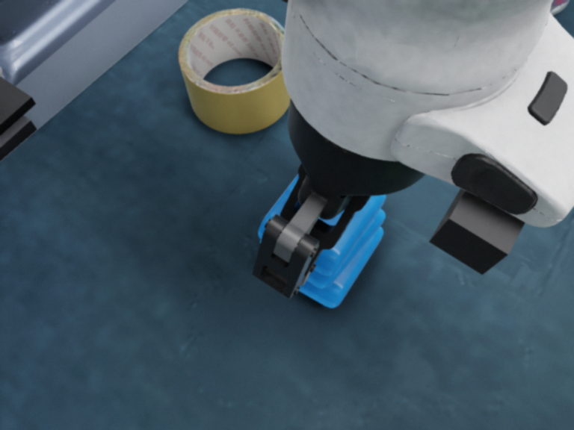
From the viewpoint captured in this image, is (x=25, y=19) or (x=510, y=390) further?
(x=25, y=19)

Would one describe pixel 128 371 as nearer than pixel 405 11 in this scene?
No

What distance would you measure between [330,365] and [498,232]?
21.6 centimetres

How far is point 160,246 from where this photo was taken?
46.4cm

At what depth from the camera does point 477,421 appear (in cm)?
39.3

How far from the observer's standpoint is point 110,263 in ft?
1.506

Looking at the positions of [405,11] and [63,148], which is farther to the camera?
[63,148]

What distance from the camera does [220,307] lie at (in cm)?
43.8

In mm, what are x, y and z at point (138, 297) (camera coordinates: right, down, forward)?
(-108, 60, 445)

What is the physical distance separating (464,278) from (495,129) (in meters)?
0.252

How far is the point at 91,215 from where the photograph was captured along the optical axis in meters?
0.480

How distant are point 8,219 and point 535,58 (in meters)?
0.411

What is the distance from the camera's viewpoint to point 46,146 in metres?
0.513

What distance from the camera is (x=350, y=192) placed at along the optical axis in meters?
0.277

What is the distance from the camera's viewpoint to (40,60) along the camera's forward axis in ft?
2.090

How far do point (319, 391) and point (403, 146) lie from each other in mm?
238

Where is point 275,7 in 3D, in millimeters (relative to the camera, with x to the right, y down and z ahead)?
(-11, -197, 577)
